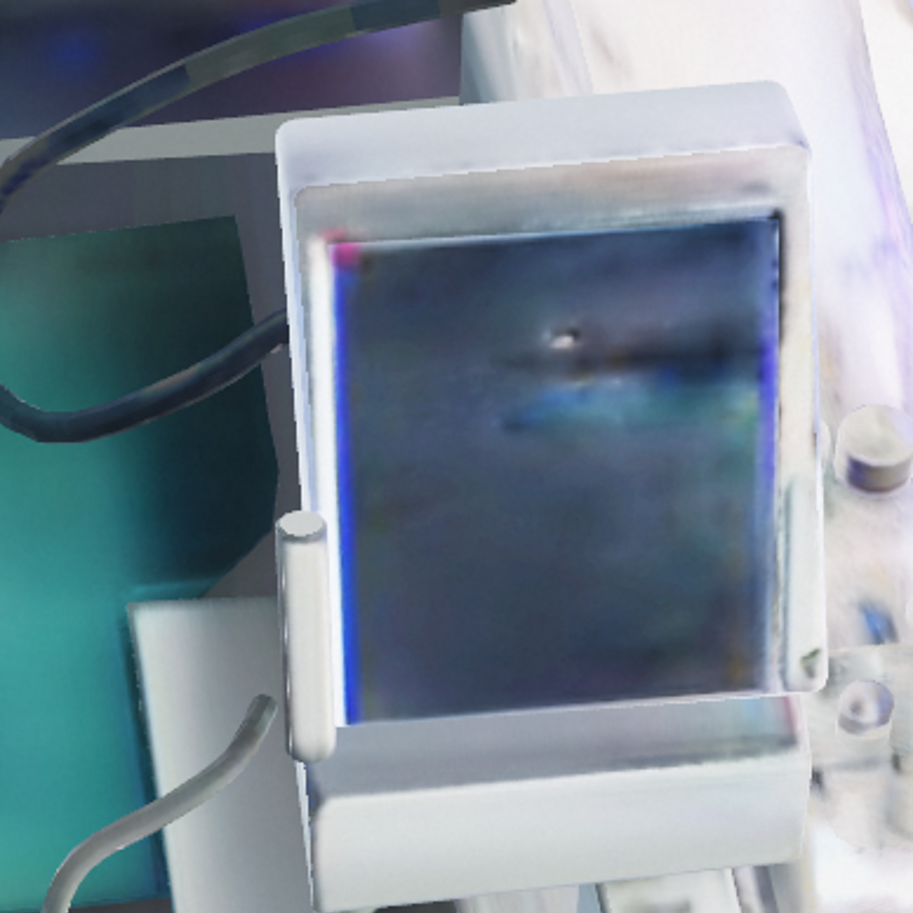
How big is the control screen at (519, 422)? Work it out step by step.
Actual size ~ 16.2 cm
Endpoints: (297, 432), (818, 409)
Size in the image = sqrt((818 - 297)**2 + (432 - 409)**2) = 522 px
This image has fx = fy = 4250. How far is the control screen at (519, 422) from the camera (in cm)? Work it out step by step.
Depth = focal length * actual size / size in the image = 4250 * 16.2 / 522 = 131.9 cm
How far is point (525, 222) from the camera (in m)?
1.266
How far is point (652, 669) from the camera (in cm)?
136.1
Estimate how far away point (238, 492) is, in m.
1.917
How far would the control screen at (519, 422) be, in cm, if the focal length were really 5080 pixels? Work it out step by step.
Depth = focal length * actual size / size in the image = 5080 * 16.2 / 522 = 157.7 cm
